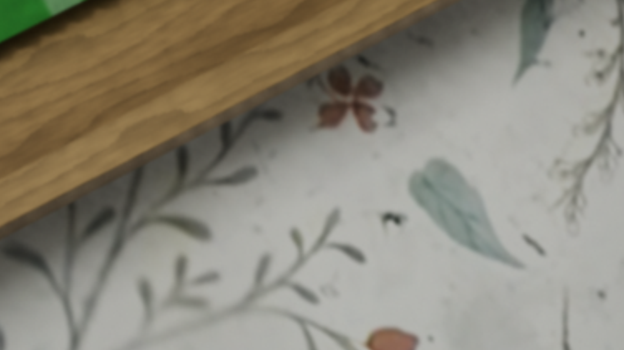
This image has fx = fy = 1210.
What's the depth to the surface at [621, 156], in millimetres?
270 mm.
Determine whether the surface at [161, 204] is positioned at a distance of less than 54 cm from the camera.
Yes.
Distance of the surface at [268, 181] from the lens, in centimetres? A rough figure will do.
27 cm.
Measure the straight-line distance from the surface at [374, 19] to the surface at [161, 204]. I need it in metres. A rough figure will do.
0.07 m.
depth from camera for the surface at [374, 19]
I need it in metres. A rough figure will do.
0.23 m.
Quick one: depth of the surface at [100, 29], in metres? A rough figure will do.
0.26 m.
